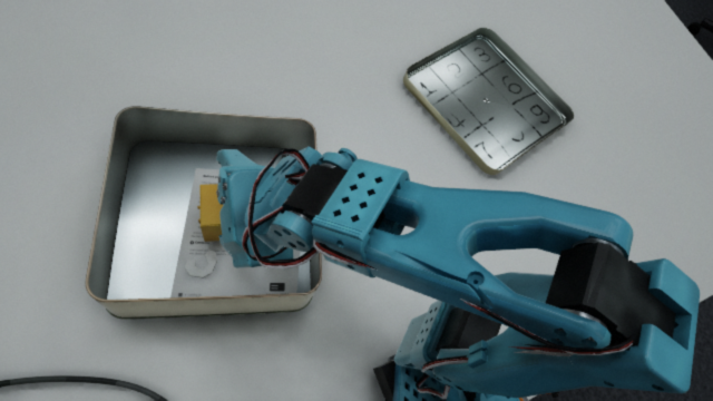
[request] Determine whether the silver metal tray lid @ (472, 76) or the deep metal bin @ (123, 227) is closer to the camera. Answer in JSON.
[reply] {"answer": "deep metal bin"}
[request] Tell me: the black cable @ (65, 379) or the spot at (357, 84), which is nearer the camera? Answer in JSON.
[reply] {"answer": "black cable @ (65, 379)"}
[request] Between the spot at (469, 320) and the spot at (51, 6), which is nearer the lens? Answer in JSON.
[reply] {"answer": "spot at (469, 320)"}
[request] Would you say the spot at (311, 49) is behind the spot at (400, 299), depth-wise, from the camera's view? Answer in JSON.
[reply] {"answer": true}
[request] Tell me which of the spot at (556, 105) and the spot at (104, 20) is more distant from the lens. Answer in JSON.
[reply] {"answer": "spot at (556, 105)"}
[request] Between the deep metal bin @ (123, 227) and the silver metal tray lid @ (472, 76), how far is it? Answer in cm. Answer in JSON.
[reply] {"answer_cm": 45.0}
